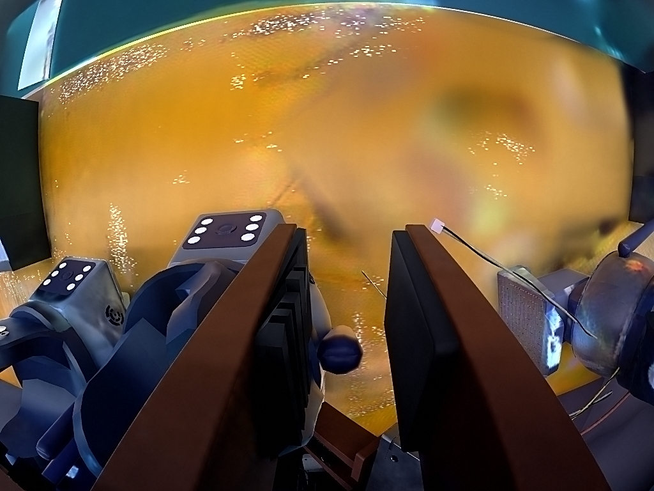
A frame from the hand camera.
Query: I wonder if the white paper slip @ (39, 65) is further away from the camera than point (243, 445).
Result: yes
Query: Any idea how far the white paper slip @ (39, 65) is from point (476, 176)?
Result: approximately 49.6 cm
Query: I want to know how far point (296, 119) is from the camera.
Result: approximately 22.1 cm
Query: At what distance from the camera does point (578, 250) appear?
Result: approximately 24.2 cm
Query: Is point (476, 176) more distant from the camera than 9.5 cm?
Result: yes
